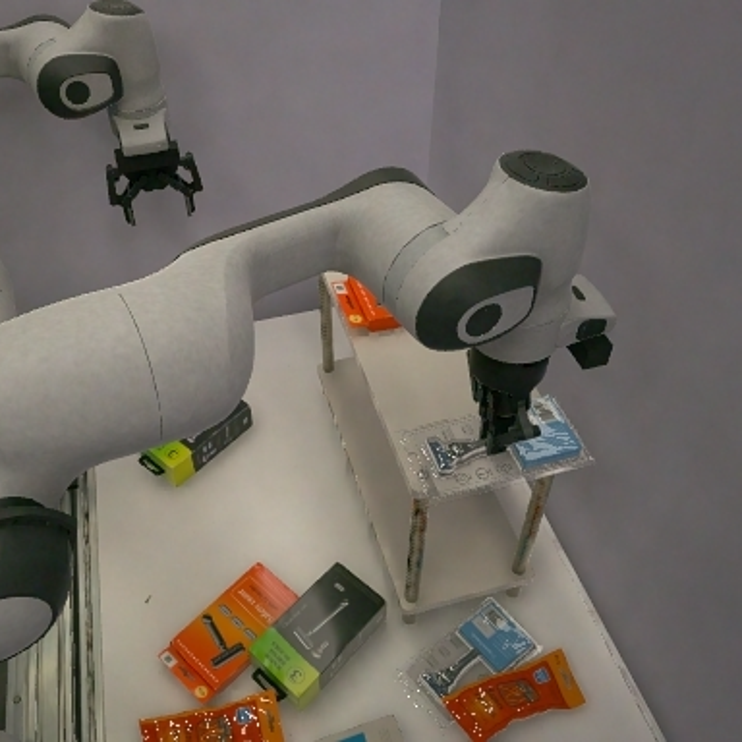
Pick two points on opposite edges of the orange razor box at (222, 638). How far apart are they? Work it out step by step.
Physical span ≈ 19.6 cm
Edge pixels: (180, 681), (280, 581)
Span in pixels = √((280 − 180)² + (681 − 581)²) = 141 px
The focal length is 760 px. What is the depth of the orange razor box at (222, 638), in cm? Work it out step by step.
Depth = focal length × physical span / span in pixels = 760 × 19.6 / 141 = 105.6 cm
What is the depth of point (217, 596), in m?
1.153
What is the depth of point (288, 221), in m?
0.604
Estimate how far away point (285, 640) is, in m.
1.042
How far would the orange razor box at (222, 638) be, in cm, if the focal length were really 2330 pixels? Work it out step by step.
Depth = focal length × physical span / span in pixels = 2330 × 19.6 / 141 = 323.9 cm
